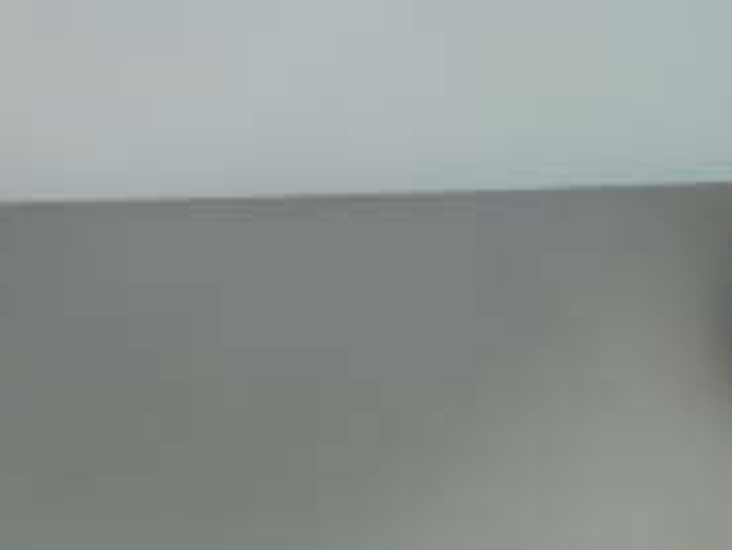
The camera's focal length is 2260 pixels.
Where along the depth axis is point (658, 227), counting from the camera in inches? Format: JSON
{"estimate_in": 14.4}
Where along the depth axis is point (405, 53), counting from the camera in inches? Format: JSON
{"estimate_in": 16.6}
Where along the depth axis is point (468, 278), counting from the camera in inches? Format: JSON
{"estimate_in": 14.2}
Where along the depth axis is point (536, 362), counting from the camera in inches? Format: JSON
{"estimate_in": 13.9}
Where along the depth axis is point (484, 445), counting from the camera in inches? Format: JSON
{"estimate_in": 13.6}
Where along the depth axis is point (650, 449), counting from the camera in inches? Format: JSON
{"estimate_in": 13.5}
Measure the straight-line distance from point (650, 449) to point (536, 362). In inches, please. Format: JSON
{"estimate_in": 0.9}
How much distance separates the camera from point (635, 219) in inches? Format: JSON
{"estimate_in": 14.4}
